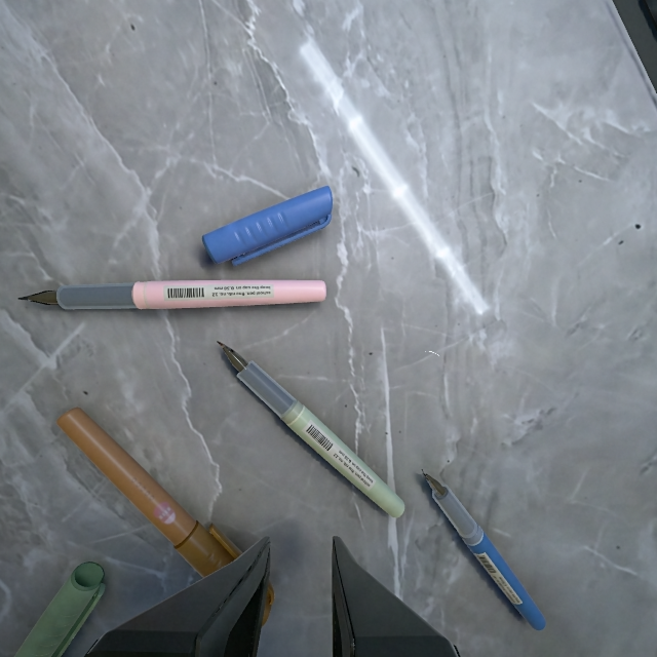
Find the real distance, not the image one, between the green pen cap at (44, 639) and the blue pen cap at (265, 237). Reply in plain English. Measured point to point, the green pen cap at (44, 639) and the blue pen cap at (265, 237) are 196 millimetres apart.
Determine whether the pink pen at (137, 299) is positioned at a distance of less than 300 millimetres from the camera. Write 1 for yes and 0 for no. 1
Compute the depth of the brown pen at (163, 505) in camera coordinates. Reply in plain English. Measured from the camera, the brown pen at (163, 505) is 139 millimetres away.
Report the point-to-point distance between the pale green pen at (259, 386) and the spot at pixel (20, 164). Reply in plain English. Between the pale green pen at (259, 386) and the spot at pixel (20, 164), the distance is 135 millimetres.
